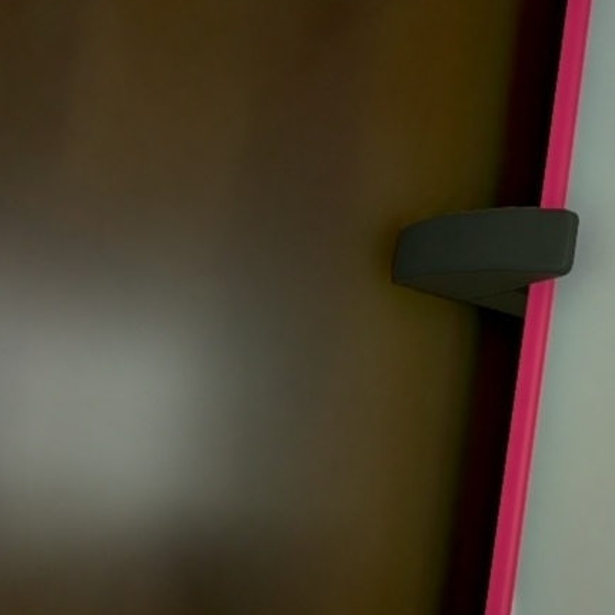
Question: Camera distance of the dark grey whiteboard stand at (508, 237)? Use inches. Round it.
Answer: 7 inches

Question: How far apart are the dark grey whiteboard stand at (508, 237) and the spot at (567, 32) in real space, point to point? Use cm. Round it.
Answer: 5 centimetres

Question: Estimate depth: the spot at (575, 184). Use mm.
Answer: 198 millimetres

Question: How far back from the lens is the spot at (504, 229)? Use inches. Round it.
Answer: 7 inches

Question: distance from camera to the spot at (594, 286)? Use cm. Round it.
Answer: 19 centimetres

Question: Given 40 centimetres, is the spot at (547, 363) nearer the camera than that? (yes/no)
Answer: Yes

